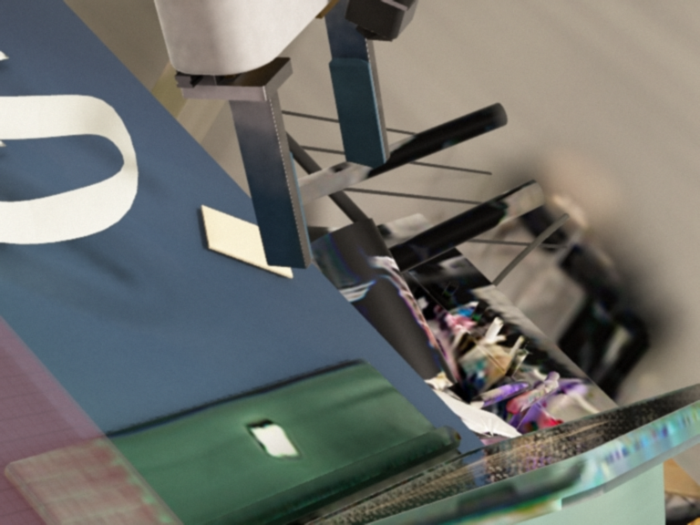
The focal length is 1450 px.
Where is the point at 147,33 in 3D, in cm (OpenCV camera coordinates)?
(-33.5, -37.9, 239.9)

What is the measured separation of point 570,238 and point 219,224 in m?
1.23

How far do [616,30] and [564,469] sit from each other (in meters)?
1.56

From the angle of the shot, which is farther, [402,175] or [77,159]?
[402,175]

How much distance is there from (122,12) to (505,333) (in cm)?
123.6

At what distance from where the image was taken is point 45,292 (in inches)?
24.46

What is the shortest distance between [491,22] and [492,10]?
16 millimetres

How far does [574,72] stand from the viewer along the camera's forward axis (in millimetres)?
1926

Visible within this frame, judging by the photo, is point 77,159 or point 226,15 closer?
point 226,15

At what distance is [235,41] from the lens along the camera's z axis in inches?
21.29

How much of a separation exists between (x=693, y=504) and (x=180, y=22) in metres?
0.93

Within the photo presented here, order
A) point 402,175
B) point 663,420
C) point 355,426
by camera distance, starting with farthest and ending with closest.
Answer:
point 402,175, point 355,426, point 663,420

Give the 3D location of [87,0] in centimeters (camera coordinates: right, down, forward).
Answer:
(-44.8, -44.8, 248.4)

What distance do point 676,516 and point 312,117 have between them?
2.335 feet

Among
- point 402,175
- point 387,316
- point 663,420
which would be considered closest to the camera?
point 663,420

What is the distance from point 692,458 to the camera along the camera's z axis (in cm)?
182.5

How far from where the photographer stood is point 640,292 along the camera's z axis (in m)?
1.87

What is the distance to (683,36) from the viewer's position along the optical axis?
1834 mm

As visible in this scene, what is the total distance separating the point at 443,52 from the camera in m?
2.05

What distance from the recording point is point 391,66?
2.10 metres

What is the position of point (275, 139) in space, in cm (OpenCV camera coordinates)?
(-3.0, -5.0, 59.0)

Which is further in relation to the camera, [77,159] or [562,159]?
[562,159]

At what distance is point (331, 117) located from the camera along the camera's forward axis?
2.17 m
